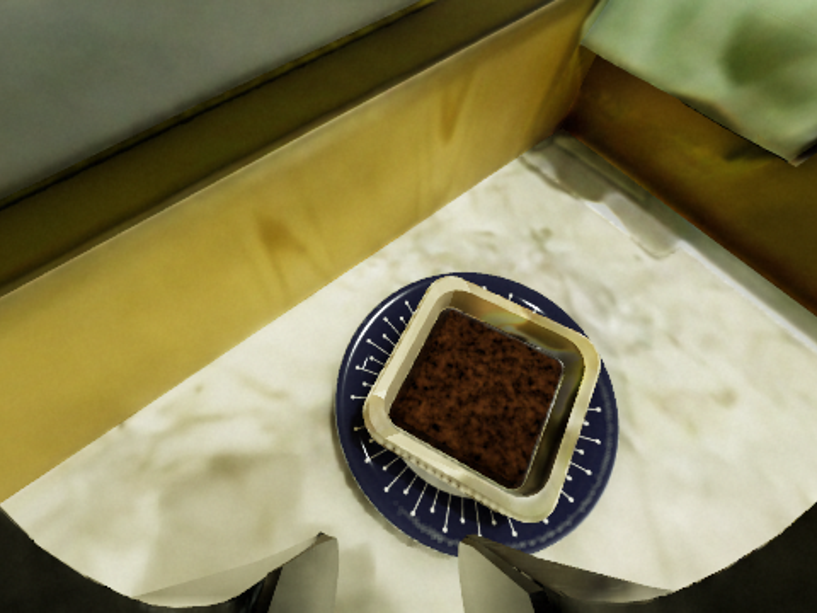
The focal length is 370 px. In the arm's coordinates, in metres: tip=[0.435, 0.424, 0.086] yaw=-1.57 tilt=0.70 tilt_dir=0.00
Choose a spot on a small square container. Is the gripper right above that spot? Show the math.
Small square container: at (472, 358)
Going straight down, the gripper lands at: (394, 504)
Offset right in the picture ≈ 0.039 m
Offset up in the picture ≈ 0.067 m
Picture right, in the arm's axes = (cos(yaw), sin(yaw)) = (cos(-1.57), sin(-1.57)) = (0.001, -1.000)
Picture up, in the arm's axes = (-sin(yaw), cos(yaw)) = (1.000, 0.001)
Move = offset right * picture right + offset up * picture up = 0.039 * (0.001, -1.000) + 0.067 * (1.000, 0.001) = (0.067, -0.039) m
Goal = tip + move = (0.435, 0.424) + (0.067, -0.039) = (0.502, 0.385) m
Distance to move = sqrt(0.067^2 + (-0.039)^2) = 0.078 m
Lined up (within 0.02 m)? 0.078 >= 0.02, so no
